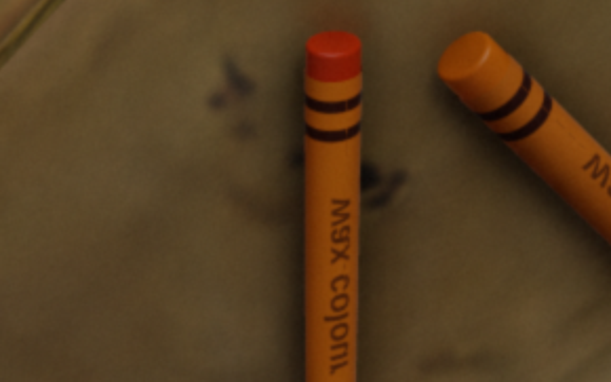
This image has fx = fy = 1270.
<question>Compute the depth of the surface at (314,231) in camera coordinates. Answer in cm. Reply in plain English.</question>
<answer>I'd estimate 18.9 cm.</answer>
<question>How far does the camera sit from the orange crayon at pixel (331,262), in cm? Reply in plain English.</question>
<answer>Approximately 19.1 cm.</answer>
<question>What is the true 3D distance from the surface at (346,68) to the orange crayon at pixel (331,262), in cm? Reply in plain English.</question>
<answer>They're about 3.1 cm apart.</answer>
